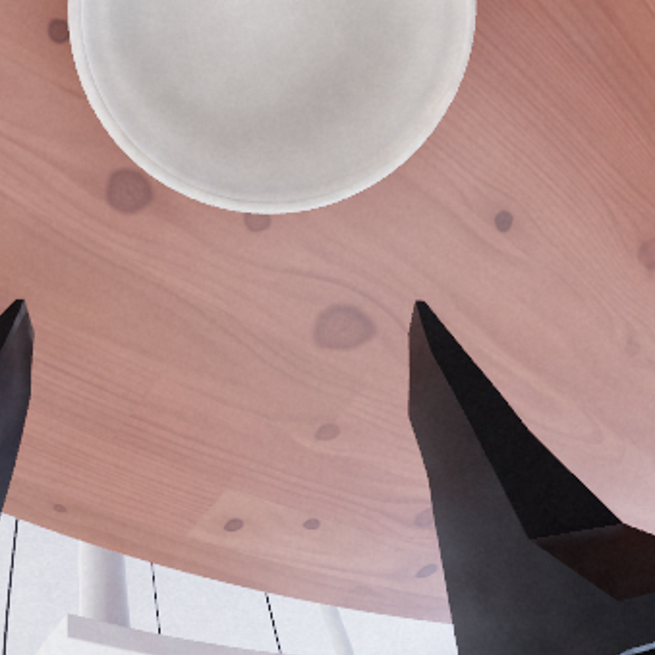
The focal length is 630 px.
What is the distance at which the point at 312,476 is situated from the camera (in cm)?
33.5

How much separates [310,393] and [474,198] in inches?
4.69

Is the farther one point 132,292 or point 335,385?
point 335,385

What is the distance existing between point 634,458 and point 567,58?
1.032 feet

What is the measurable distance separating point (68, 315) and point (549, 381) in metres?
0.264

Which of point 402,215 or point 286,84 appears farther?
point 402,215

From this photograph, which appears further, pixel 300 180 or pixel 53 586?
pixel 53 586

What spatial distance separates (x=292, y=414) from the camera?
1.009 feet

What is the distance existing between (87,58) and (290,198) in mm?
71

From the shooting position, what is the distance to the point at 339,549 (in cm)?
37.8

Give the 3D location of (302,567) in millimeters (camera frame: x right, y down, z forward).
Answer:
(-13, 150, 377)

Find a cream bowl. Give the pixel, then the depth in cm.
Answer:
(294,72), 21.4 cm

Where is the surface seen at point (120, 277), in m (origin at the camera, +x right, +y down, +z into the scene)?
(-0.083, -0.019, 0.243)

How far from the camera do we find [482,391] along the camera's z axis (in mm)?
107

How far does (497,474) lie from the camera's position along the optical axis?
0.306 ft

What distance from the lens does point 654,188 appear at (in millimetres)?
309

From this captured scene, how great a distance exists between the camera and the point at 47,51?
0.190 metres

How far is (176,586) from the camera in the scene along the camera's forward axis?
1.499 meters
